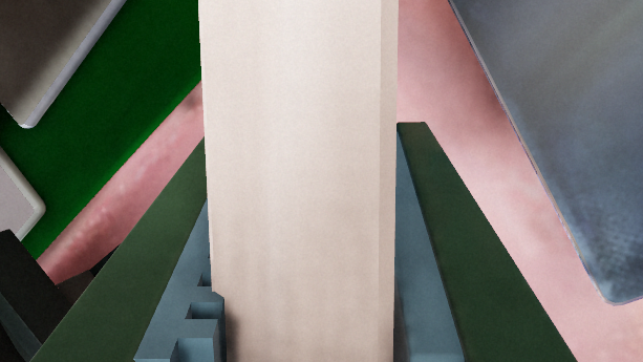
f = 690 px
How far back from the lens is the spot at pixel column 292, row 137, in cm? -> It's 3.9 centimetres away.
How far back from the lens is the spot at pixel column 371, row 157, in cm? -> It's 3.9 centimetres away.
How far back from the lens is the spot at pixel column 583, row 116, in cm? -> It's 31.4 centimetres away.
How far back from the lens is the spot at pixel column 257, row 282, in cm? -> It's 4.1 centimetres away.
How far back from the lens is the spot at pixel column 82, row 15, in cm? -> It's 53.3 centimetres away.
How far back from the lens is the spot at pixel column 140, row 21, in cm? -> It's 53.0 centimetres away.
